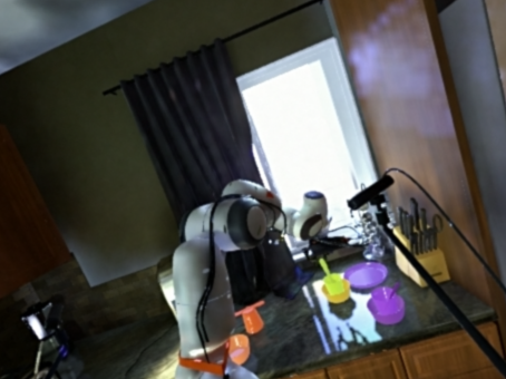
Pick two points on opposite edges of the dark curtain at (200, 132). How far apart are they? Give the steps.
True size ~ 53.5 cm
Edges: (148, 154), (247, 114)
Apparent size = sqrt((247 - 148)**2 + (154 - 114)**2) = 107 px
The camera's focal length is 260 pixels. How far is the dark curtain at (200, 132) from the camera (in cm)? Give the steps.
Distance from the camera = focal length * true size / apparent size = 260 * 53.5 / 107 = 130.0 cm
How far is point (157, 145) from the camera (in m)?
1.336
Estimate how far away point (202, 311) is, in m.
0.459
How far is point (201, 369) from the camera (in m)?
0.478
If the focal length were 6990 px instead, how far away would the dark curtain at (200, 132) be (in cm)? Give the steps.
Distance from the camera = focal length * true size / apparent size = 6990 * 53.5 / 107 = 3495.0 cm
